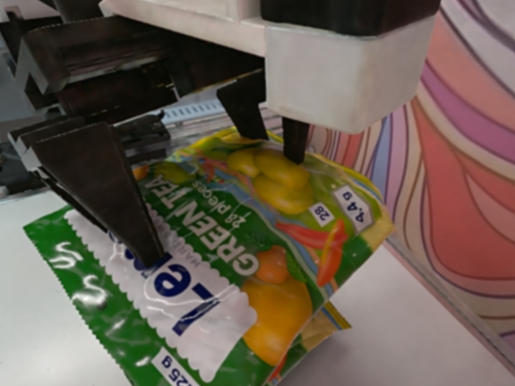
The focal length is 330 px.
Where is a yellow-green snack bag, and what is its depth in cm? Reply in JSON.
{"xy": [294, 237], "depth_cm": 14.1}
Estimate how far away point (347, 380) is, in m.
0.258
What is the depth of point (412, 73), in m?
0.078
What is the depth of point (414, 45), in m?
0.072
